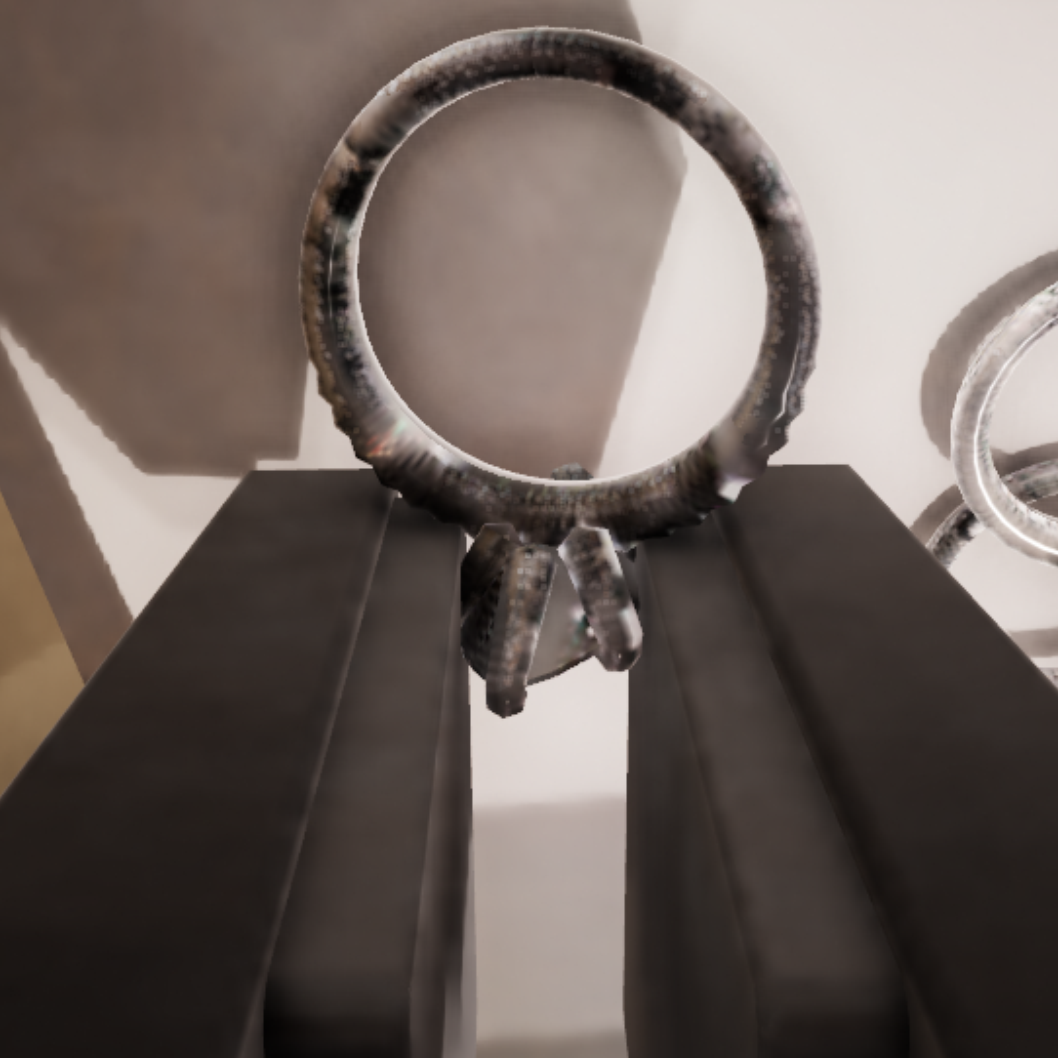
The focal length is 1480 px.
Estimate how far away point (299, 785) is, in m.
0.037
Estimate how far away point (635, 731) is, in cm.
6.3
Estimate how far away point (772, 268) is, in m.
0.051
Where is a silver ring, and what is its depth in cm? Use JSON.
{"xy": [545, 563], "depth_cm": 5.6}
